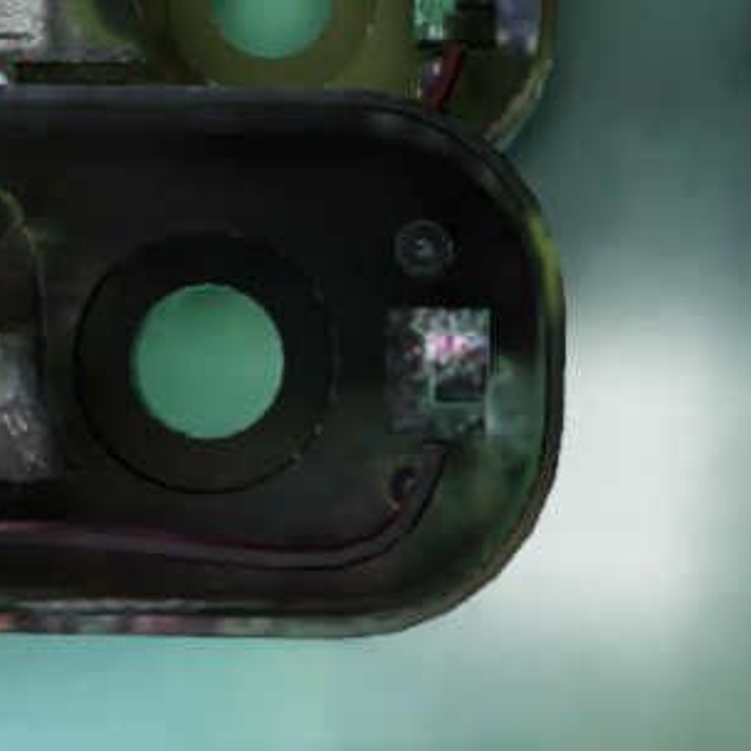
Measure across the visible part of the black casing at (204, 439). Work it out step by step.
Physical size ~ 7.1 cm
Endpoints: (202, 637), (209, 86)
Apparent size = sqrt((209 - 202)**2 + (637 - 86)**2) = 551 px
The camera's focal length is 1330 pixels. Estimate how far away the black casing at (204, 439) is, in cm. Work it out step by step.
Distance = focal length * physical size / apparent size = 1330 * 7.1 / 551 = 17.1 cm
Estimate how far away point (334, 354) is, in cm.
19.0
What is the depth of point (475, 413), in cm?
18.1
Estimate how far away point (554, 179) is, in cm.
24.2
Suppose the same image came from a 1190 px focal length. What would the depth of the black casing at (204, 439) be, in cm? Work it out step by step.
Distance = focal length * physical size / apparent size = 1190 * 7.1 / 551 = 15.3 cm
